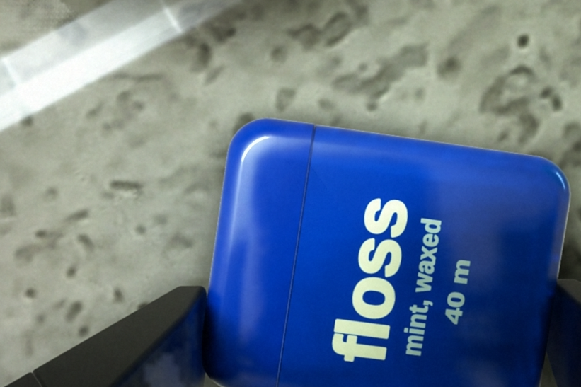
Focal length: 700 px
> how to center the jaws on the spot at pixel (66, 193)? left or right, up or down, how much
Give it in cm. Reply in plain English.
Needs 5.1 cm left and 1.5 cm up to point at the spot at pixel (66, 193).
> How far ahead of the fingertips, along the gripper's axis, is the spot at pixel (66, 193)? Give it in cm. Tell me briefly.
1.8 cm.
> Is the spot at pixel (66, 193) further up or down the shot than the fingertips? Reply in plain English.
The spot at pixel (66, 193) is further up in the shot.
